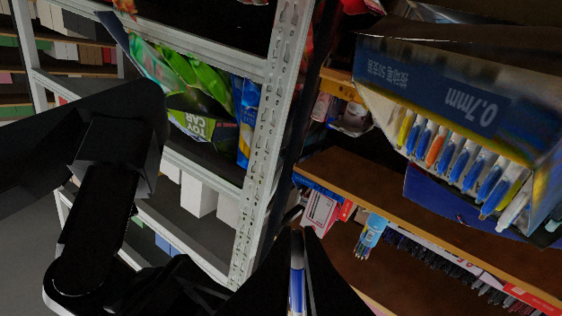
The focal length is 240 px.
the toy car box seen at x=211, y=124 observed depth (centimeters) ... 68.1
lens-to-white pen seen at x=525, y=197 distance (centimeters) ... 17.4
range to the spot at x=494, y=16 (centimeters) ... 15.7
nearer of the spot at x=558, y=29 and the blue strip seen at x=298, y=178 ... spot at x=558, y=29
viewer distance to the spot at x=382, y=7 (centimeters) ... 22.6
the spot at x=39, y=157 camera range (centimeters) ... 33.3
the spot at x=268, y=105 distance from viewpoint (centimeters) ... 60.6
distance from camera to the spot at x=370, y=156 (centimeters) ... 86.9
